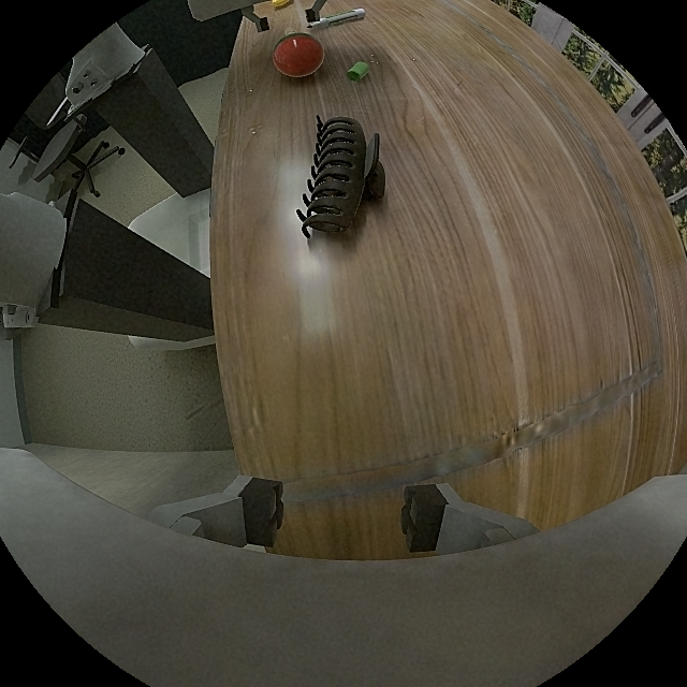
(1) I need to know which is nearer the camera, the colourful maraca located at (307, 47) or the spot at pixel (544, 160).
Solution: It's the colourful maraca located at (307, 47).
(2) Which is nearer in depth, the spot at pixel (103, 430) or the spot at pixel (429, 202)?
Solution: It looks like the spot at pixel (429, 202) is nearer.
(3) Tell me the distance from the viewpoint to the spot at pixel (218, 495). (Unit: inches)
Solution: Depth: 2.4 in.
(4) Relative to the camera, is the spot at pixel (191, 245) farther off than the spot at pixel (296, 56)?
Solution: Yes
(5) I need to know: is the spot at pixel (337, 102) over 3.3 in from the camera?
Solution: Yes
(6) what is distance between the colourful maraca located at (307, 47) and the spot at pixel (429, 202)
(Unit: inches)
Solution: Around 8.3 in, point to point.
